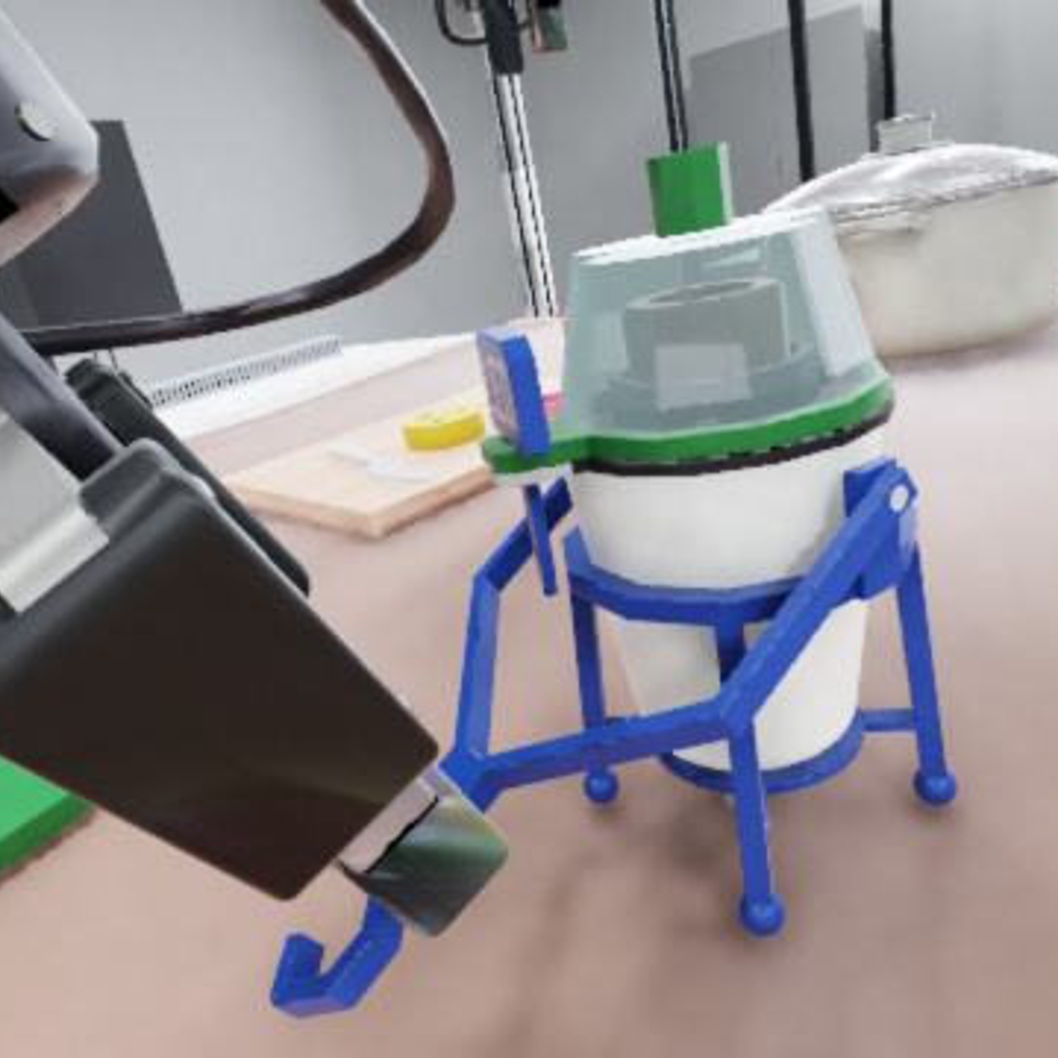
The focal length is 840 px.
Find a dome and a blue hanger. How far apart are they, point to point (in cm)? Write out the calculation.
Dome: pixel (733, 348), depth: about 16.4 cm
Blue hanger: pixel (847, 562), depth: about 16.1 cm
Gap in the image plane: about 4.7 cm
Depth gap = 16.4 - 16.1 = 0.3 cm
Distance = sqrt(gap in the image plane^2 + depth gap^2) = sqrt(4.7^2 + 0.3^2) = 4.7 cm
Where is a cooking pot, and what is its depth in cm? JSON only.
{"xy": [874, 186], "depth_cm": 65.0}
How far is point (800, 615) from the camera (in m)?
0.157
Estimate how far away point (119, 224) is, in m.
1.474
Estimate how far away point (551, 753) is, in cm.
17.0
